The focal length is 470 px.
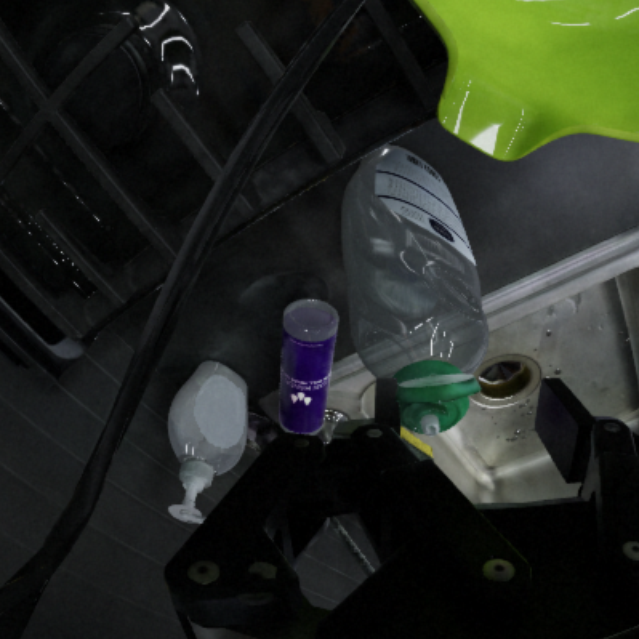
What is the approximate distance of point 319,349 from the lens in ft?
1.27

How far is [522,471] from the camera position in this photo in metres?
0.77

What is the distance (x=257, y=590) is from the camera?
0.07 m

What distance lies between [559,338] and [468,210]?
0.34 metres

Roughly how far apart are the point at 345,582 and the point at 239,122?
0.60 meters

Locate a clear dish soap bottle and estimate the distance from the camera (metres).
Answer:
(426, 292), 0.177 metres

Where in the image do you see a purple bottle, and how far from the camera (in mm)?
[298,349], 388 mm

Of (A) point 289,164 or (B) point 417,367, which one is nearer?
(B) point 417,367

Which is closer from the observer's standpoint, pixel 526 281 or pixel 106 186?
pixel 106 186

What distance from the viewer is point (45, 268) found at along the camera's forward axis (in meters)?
0.32

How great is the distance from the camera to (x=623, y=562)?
57mm

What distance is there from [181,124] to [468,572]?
230mm

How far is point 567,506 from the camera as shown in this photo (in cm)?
8.4

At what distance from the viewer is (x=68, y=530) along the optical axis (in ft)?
0.22

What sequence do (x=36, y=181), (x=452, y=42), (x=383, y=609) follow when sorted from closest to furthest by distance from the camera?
1. (x=383, y=609)
2. (x=452, y=42)
3. (x=36, y=181)

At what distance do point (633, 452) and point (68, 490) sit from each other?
15.78 inches

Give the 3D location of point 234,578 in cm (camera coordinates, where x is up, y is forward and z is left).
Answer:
(-4.3, 6.9, 1.5)

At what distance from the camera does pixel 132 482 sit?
40.3 centimetres

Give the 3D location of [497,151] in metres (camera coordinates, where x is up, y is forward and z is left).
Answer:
(0.056, 0.138, -0.058)

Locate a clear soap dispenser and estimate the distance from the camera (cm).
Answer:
(213, 426), 42.0 cm
